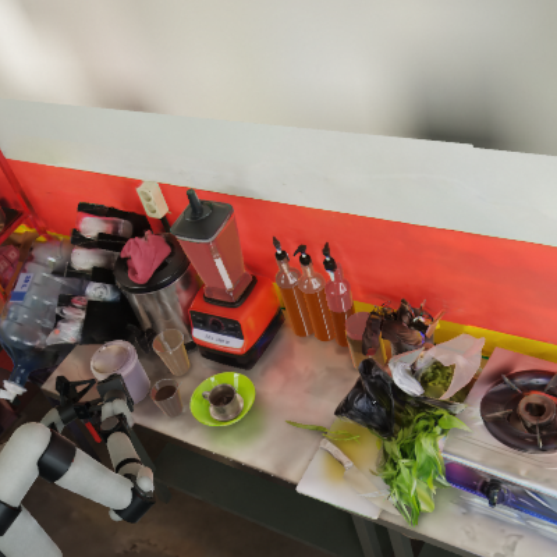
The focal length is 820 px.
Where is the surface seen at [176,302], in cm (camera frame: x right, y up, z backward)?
(-28.6, -6.8, -227.0)

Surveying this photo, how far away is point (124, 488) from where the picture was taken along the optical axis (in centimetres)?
161.0

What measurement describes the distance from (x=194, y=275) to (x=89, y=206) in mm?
367

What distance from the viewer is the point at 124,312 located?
240.2 cm

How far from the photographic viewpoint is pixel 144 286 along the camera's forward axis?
2.197 metres

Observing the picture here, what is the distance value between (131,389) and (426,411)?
812 mm

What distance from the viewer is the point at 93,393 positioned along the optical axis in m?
2.325

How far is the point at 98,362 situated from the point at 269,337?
0.481 m

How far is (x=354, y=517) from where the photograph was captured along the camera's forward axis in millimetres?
2192

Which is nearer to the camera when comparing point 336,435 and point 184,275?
point 336,435

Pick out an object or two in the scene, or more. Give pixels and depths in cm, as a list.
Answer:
- black plastic bag (371,369): 194.0 cm
- blender jug (224,258): 210.7 cm
- red-orange blender (229,341): 222.6 cm

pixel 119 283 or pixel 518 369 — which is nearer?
pixel 518 369

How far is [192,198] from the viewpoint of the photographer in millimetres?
2031

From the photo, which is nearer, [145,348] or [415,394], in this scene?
[415,394]

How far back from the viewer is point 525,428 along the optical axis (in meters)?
1.829

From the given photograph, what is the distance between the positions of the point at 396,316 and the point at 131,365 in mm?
712

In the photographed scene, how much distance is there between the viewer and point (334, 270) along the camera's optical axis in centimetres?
206.6

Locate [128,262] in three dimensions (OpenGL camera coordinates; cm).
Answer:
(-41.5, 4.5, -225.6)
